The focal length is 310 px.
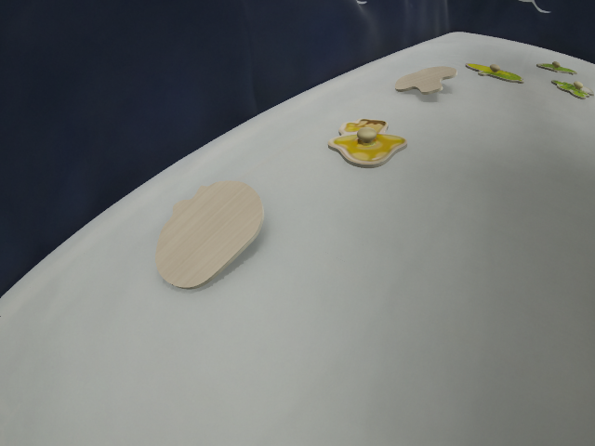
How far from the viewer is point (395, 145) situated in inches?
7.27

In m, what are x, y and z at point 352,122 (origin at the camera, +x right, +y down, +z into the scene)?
(0.041, -0.075, 0.219)

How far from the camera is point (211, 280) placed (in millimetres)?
128

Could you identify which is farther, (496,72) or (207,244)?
(496,72)

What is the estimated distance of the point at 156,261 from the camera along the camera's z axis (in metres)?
0.138

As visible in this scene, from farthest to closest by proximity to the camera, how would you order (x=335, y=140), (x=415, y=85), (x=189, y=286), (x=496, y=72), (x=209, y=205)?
(x=496, y=72) > (x=415, y=85) > (x=335, y=140) > (x=209, y=205) > (x=189, y=286)

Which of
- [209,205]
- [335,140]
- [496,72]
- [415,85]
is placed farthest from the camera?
[496,72]

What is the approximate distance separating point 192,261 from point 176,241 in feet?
0.055

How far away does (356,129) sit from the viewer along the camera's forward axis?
0.685 feet

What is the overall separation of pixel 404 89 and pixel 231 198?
20.3cm

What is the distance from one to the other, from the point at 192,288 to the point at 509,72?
1.337ft

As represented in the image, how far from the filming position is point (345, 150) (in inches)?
7.46

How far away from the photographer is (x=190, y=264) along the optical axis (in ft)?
0.434

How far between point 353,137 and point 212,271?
130 millimetres

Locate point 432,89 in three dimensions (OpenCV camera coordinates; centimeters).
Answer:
(11.6, -11.5, 23.0)

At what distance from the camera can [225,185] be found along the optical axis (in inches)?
5.97

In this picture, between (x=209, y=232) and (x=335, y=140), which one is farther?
(x=335, y=140)

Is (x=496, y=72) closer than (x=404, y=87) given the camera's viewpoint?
No

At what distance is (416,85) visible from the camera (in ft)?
0.820

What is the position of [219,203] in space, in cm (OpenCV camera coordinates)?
(-3.8, -1.0, 14.6)

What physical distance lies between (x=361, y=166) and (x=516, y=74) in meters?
0.288

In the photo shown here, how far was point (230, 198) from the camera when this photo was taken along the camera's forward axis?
0.146 metres
